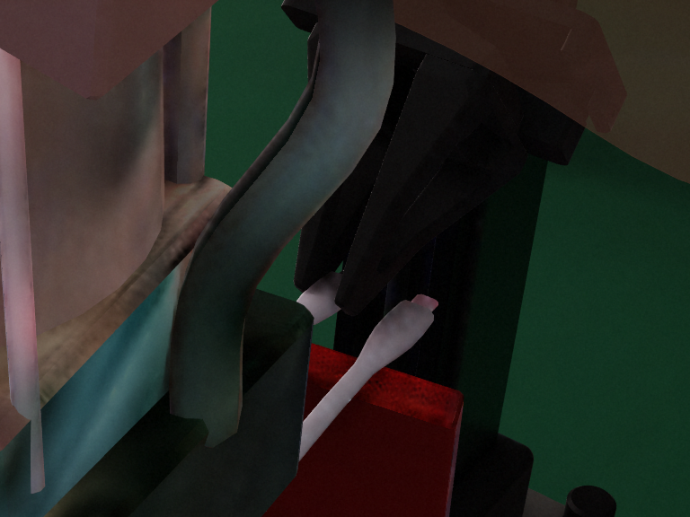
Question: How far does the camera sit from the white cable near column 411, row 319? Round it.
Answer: 54 cm

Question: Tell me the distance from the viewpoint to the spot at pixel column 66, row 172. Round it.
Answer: 25 cm

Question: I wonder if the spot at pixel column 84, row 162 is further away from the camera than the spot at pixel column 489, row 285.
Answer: nope

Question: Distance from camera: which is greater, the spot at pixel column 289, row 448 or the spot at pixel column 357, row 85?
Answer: the spot at pixel column 289, row 448

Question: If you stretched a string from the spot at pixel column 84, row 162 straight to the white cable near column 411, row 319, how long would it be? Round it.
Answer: 29 cm

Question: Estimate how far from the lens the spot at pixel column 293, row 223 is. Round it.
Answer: 27 cm

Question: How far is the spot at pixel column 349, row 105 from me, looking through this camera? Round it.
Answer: 25 cm

